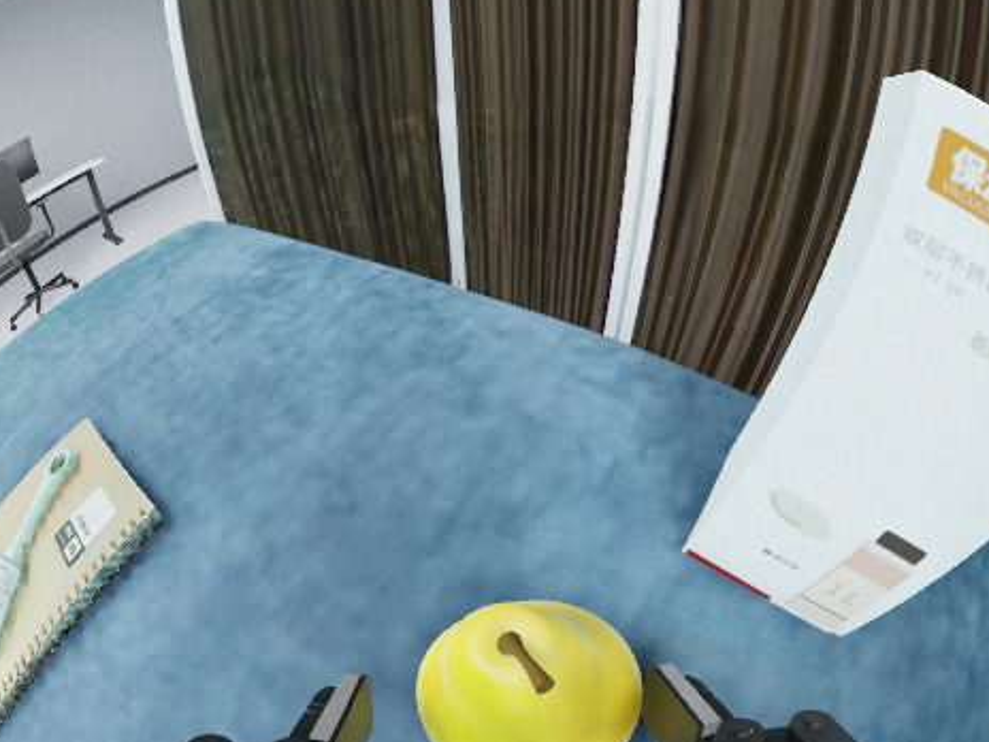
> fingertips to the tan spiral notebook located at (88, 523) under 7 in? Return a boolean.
False
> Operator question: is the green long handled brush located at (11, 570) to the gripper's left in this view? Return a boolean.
True
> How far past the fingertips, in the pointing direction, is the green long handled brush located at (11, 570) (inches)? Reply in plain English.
Along the tool axis, the green long handled brush located at (11, 570) sits beyond the tool tip by 1.3 in.
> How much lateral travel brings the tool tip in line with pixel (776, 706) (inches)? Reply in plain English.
In the left-right direction, pixel (776, 706) is displaced from the claw by 4.7 in to the right.
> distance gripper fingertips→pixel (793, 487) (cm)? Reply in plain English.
The Euclidean distance from the gripper fingertips to pixel (793, 487) is 11.9 cm.
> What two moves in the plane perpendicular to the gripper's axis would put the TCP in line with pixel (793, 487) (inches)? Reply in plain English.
The alignment correction needed for pixel (793, 487) in the gripper's own frame is 4.0 in to the right and 2.4 in up.
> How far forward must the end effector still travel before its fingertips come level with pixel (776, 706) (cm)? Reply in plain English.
To be level with pixel (776, 706), the gripper must still advance 1.4 cm.
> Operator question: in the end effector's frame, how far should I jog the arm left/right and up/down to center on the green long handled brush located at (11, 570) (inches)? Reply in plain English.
To center the green long handled brush located at (11, 570) on the tool axis, the gripper moves 11.7 in to the left and 0.6 in down.
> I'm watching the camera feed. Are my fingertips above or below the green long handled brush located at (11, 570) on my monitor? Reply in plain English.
In the image, the fingertips are below the green long handled brush located at (11, 570).
